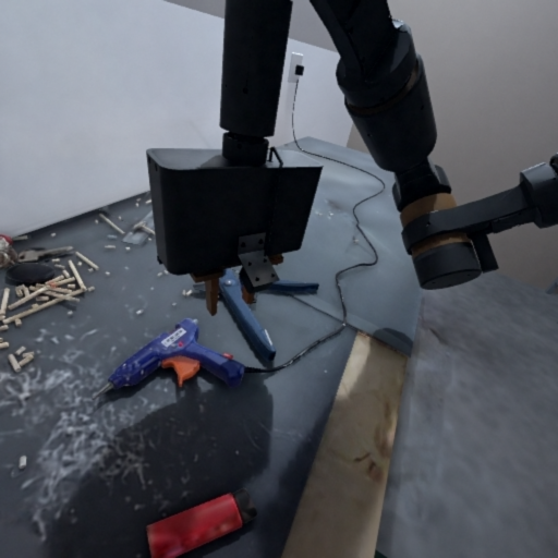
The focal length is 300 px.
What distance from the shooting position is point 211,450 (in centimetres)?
28.1

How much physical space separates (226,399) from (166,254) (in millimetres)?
174

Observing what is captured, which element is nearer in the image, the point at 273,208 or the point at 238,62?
the point at 238,62

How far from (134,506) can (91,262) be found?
34.4 cm

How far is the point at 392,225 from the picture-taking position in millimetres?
772

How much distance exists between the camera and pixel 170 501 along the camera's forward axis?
24.5 cm

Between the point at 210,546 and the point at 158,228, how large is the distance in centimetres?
24.6

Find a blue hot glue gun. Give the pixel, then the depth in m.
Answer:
(140, 364), 0.316 m

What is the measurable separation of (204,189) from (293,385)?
24.3 centimetres

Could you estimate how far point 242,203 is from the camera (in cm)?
23.9

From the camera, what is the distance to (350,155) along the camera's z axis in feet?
4.251

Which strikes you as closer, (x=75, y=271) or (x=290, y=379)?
(x=290, y=379)

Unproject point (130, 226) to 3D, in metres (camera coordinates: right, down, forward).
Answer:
(-0.278, -0.099, 0.562)

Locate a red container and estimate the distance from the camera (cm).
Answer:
(222, 512), 23.4 cm

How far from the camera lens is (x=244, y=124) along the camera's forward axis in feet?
0.692

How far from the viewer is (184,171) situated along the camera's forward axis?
7.81 inches

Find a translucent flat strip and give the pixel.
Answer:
[137, 239]

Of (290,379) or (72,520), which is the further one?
(290,379)

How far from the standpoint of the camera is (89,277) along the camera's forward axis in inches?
17.16

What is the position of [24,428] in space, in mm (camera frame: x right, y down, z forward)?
(-227, 134, 269)
